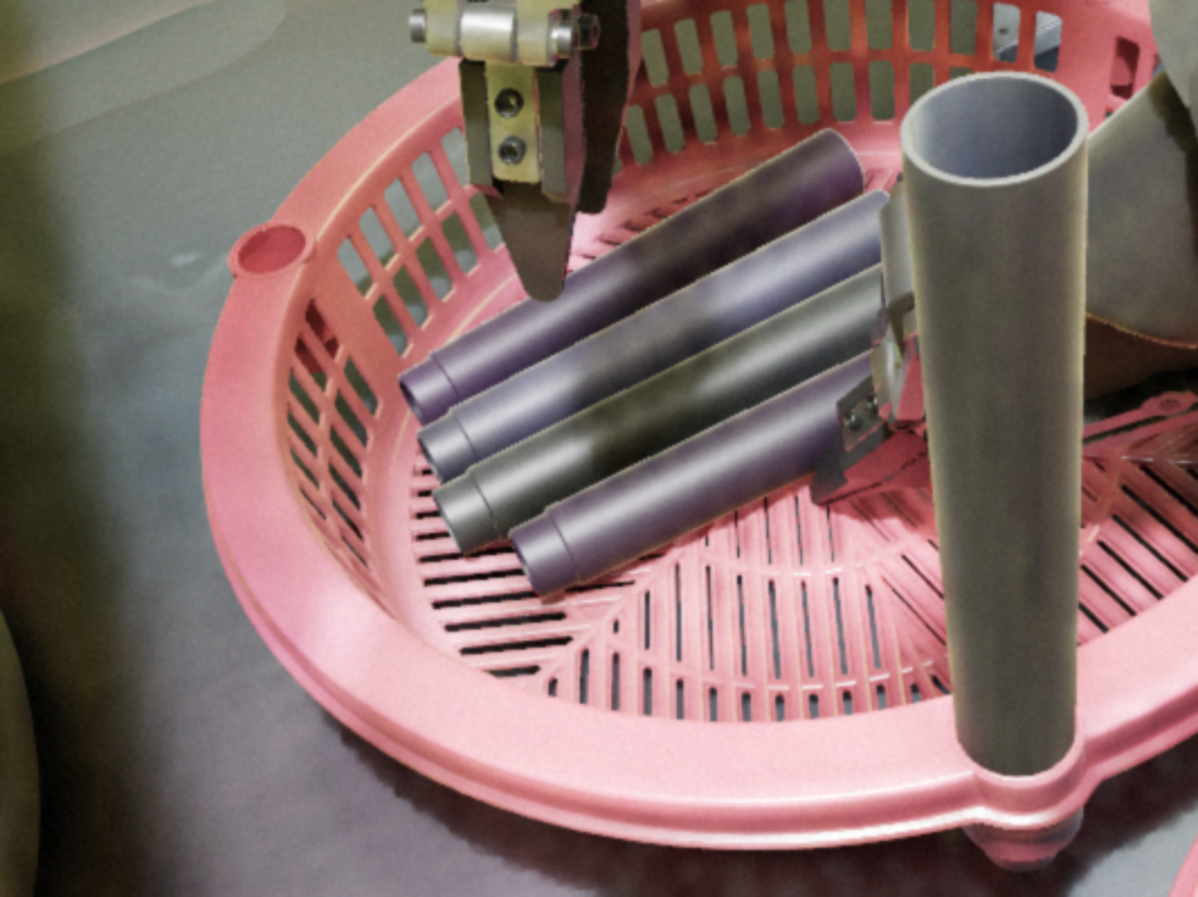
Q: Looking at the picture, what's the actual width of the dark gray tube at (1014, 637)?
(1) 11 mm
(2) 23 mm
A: 2
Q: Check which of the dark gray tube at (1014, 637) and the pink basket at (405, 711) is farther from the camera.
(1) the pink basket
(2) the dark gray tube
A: 1
